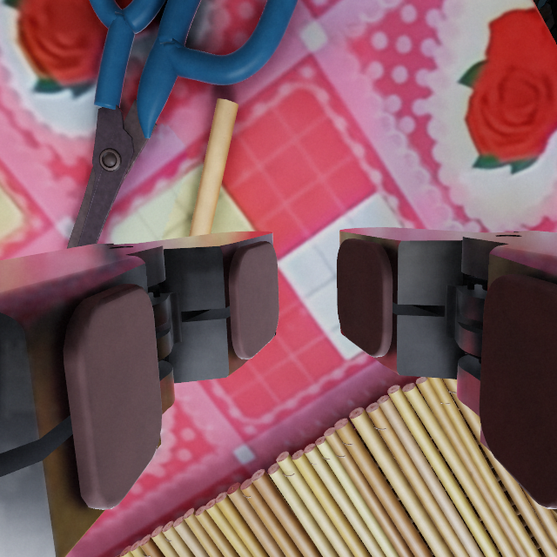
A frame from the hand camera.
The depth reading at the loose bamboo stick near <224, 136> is 20.2 centimetres.
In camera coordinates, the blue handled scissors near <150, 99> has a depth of 19.8 centimetres.
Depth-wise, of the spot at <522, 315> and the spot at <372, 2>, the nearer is the spot at <522, 315>.
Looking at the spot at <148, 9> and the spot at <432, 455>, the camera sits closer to the spot at <148, 9>.
